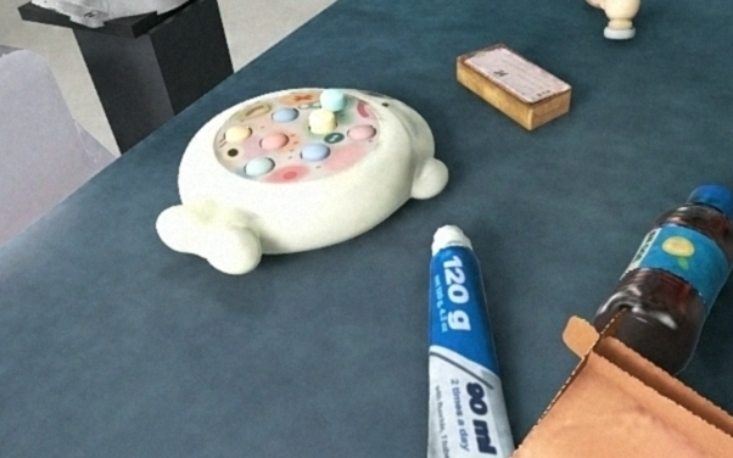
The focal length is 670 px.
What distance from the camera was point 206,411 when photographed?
41.7cm

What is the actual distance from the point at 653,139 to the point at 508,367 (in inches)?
11.39

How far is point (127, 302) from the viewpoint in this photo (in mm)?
494

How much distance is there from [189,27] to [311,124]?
0.454m

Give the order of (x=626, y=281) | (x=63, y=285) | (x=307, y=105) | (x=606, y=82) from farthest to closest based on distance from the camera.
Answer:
(x=606, y=82) > (x=307, y=105) > (x=63, y=285) > (x=626, y=281)

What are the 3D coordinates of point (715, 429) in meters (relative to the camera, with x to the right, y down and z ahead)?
(0.123, 0.071, 0.235)

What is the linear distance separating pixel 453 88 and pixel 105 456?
1.529 ft

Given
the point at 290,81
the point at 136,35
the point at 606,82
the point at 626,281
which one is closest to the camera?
the point at 626,281

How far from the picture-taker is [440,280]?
1.458 ft

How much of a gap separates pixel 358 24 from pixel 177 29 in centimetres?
25.4

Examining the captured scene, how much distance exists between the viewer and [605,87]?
2.171ft

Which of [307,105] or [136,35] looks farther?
[136,35]

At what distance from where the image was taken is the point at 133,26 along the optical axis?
84.1cm

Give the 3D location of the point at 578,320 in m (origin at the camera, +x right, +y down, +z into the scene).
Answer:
(0.089, 0.038, 0.280)

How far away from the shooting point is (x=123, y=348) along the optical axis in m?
0.461

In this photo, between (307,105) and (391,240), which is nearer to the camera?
(391,240)

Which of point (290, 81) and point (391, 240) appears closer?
point (391, 240)

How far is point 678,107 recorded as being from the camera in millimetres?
622

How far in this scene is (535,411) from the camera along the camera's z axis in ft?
1.295

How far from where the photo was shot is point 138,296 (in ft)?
1.632

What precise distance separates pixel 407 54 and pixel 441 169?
0.255m

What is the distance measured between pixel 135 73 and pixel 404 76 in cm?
40.9

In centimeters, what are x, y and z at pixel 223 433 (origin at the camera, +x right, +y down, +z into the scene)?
(-8.4, 12.0, 40.4)
